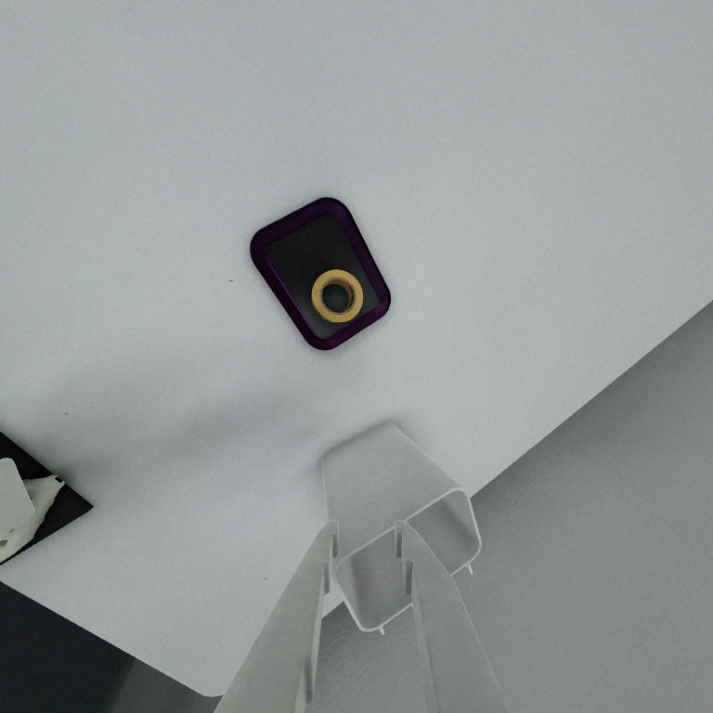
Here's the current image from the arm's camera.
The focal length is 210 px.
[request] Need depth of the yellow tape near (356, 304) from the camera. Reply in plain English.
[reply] The camera is 17.5 centimetres from the yellow tape near (356, 304).
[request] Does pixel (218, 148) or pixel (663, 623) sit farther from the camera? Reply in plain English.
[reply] The more distant is pixel (663, 623).
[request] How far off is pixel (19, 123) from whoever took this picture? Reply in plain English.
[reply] 12.6 centimetres.
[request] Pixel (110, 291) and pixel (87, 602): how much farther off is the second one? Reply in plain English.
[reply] Looks like 2.7 centimetres.
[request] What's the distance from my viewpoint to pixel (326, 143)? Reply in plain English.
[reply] About 17.0 centimetres from the camera.
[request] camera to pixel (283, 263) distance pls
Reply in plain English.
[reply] Its depth is about 17.2 centimetres.
